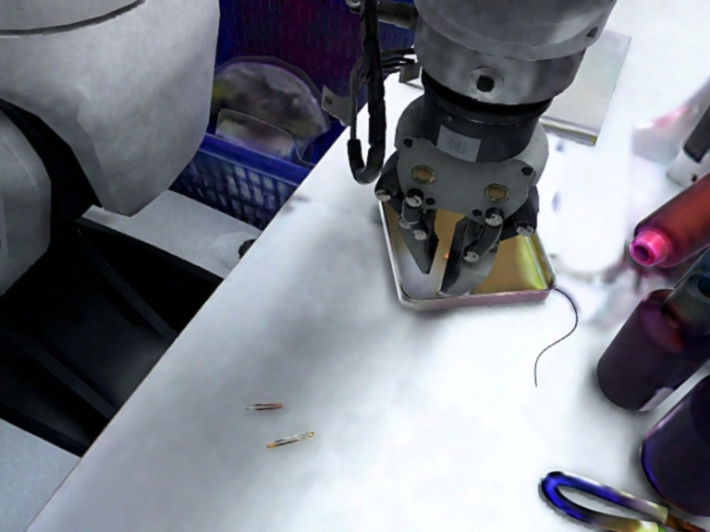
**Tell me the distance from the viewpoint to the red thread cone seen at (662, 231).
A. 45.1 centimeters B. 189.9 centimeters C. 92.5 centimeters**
A

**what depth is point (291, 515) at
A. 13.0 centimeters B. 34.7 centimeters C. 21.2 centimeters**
B

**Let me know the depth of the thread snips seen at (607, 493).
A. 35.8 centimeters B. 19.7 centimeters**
A

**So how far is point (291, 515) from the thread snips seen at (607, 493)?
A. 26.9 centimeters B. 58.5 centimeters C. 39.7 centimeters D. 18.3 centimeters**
D

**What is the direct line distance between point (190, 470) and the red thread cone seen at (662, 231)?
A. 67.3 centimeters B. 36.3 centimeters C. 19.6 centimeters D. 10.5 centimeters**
B

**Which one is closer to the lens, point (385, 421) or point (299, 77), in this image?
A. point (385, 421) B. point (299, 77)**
A

